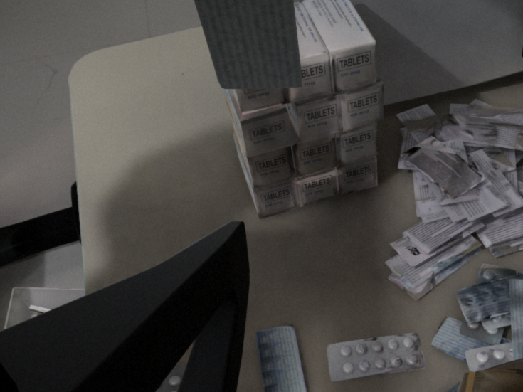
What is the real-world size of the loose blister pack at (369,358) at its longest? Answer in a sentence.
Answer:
I'd say 79 millimeters.
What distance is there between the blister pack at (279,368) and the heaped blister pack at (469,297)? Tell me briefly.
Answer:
Estimated: 172 millimeters.
